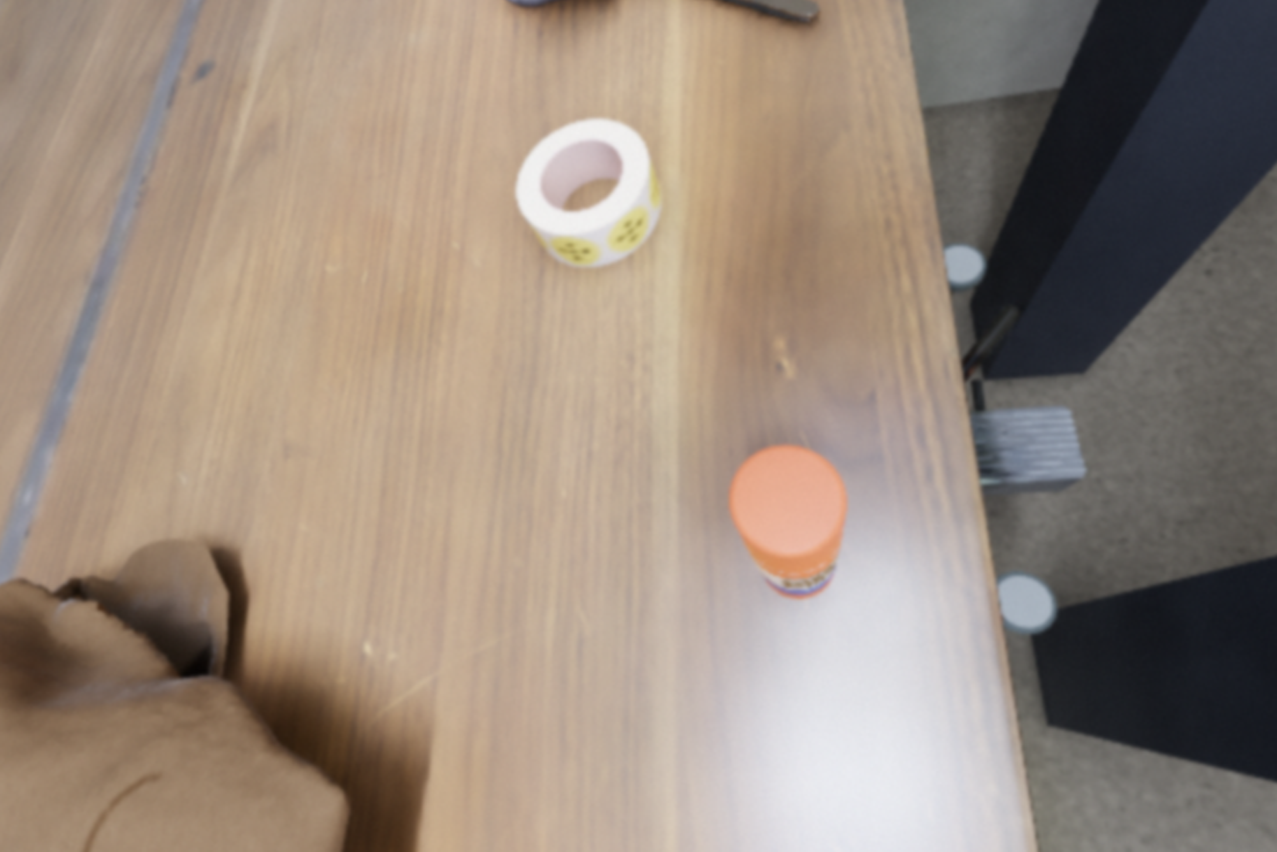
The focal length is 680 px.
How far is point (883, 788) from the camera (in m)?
0.218
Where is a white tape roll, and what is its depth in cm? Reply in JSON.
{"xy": [609, 237], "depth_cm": 30.3}
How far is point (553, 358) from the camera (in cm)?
31.0
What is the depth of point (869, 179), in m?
0.298
